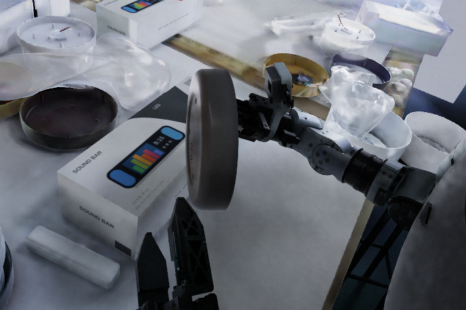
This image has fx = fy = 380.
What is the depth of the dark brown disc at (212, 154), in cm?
42.5
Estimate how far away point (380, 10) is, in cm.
136.8
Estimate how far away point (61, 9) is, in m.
1.07
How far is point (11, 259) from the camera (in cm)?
47.7
